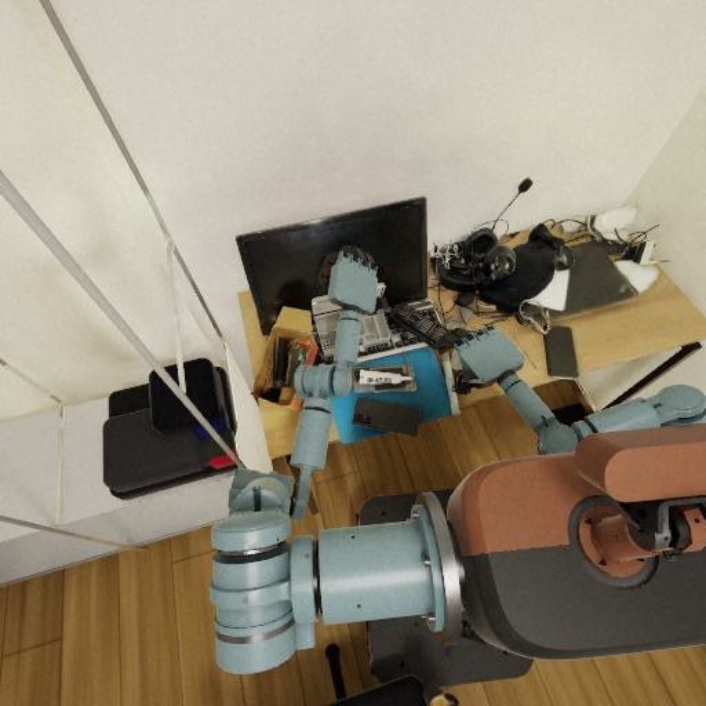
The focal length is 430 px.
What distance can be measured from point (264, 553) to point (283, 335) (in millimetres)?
681

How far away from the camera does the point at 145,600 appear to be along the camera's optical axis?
154.1 cm

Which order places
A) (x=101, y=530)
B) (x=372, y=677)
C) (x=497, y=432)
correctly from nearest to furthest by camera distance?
1. (x=372, y=677)
2. (x=101, y=530)
3. (x=497, y=432)

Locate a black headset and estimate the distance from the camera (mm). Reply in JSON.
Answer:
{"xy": [499, 268], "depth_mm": 1198}

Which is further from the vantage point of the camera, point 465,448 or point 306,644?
point 465,448

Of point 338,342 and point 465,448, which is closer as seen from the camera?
point 338,342

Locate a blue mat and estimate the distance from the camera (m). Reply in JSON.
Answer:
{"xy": [435, 382], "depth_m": 1.130}

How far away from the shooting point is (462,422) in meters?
1.867

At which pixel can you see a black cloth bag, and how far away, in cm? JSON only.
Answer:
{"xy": [530, 270], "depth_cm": 122.1}

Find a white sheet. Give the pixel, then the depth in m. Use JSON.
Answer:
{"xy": [557, 295], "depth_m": 1.210}

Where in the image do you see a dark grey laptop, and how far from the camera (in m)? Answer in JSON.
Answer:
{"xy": [589, 293], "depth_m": 1.220}

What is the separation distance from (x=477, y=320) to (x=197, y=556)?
4.302 feet

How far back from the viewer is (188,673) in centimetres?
143.8

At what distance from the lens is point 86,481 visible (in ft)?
3.943

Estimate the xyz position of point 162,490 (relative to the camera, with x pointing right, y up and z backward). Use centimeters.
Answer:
(-51.1, -36.7, -116.5)

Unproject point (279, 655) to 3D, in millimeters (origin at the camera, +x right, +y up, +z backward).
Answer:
(-81, -333, -478)

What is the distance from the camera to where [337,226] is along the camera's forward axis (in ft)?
3.474

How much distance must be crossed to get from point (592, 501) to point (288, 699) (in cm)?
141.3

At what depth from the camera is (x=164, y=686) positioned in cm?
142.2

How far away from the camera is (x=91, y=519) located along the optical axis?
1.617 meters

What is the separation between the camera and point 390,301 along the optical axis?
1.208 meters

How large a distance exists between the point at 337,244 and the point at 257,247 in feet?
0.641
